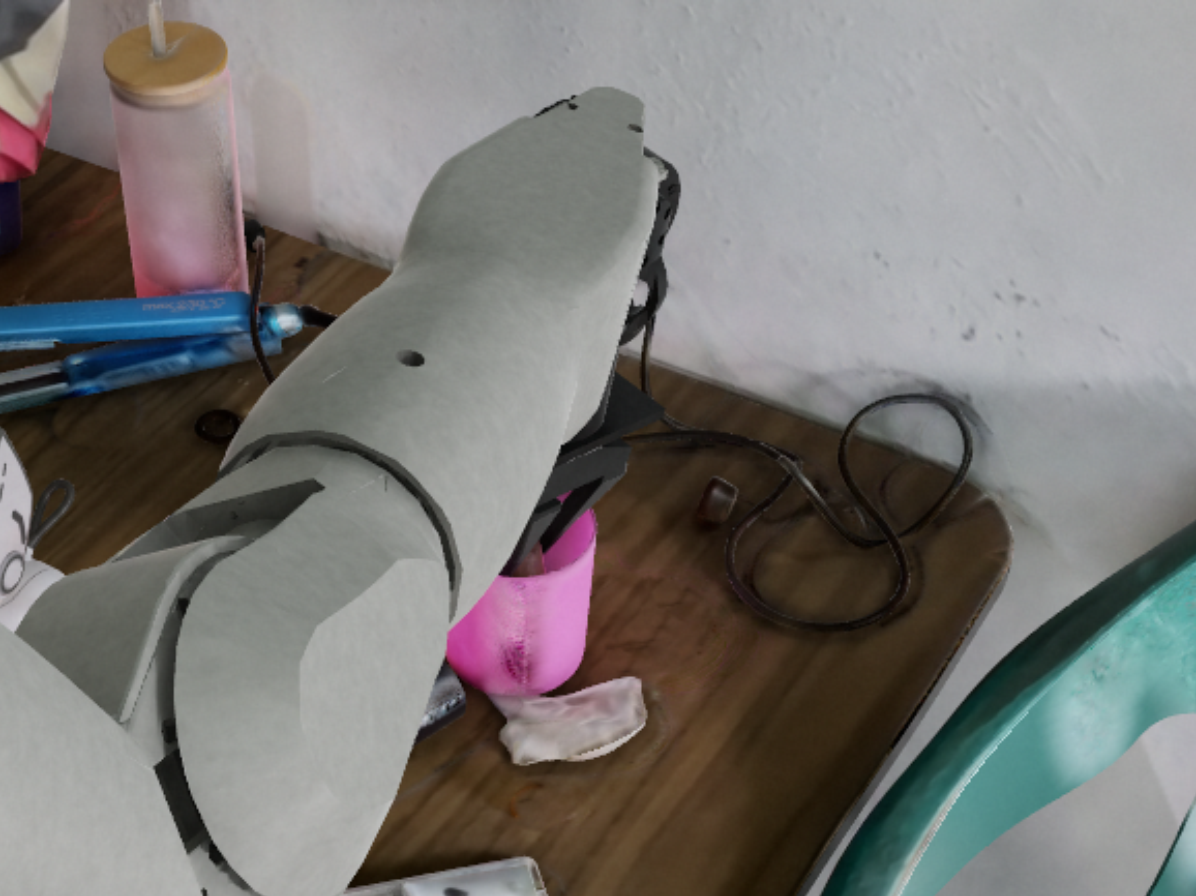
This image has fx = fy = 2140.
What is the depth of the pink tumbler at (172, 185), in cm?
130.6
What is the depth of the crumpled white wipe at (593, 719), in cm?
113.6
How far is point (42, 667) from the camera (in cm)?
53.0
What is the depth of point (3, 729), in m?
0.50
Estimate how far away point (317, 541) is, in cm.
64.6
